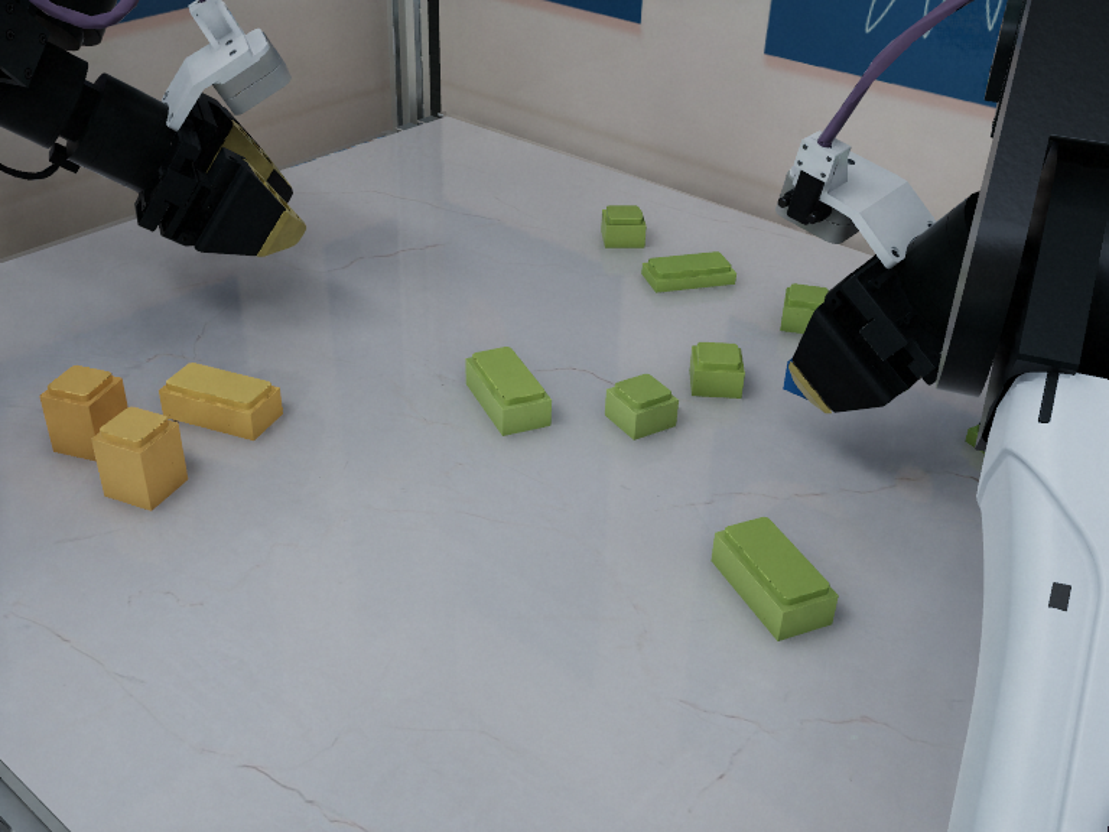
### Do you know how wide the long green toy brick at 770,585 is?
4 centimetres

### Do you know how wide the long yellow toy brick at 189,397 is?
4 centimetres

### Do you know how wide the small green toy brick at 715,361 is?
4 centimetres

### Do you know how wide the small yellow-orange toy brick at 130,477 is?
4 centimetres

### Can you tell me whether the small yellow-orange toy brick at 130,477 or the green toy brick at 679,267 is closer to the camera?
The small yellow-orange toy brick

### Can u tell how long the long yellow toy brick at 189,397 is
7 centimetres

